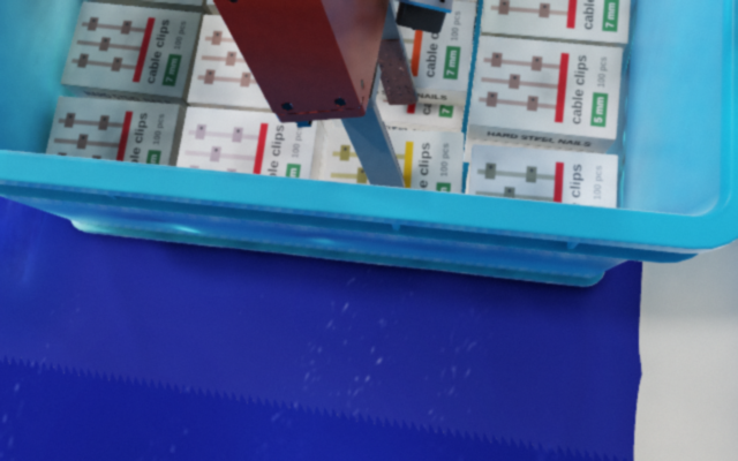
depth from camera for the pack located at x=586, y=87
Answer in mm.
426 mm

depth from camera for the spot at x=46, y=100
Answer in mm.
460 mm

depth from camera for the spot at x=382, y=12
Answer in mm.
322 mm

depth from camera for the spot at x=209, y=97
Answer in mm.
450 mm

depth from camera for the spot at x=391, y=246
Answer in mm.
424 mm

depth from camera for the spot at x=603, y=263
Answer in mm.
388 mm

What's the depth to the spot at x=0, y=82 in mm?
415 mm

